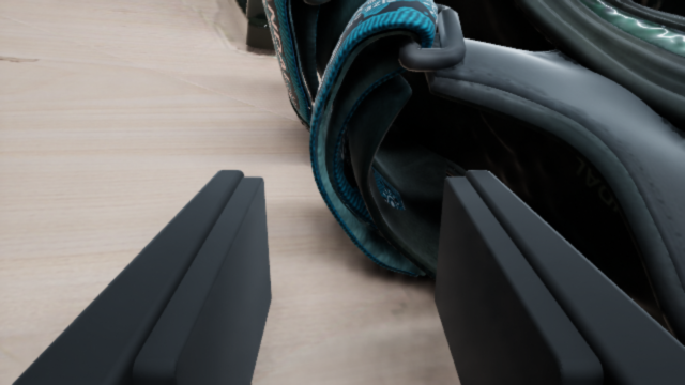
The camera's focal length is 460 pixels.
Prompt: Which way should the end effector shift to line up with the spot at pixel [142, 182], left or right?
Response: left

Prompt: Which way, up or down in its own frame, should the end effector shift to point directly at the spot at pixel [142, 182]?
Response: down

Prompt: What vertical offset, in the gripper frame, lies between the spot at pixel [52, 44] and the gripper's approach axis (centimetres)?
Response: up 2.1

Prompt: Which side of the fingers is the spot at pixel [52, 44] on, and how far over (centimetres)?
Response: left 12.5

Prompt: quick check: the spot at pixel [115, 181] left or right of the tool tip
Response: left

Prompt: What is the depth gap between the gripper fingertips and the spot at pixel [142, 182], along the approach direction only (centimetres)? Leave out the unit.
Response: 5.4

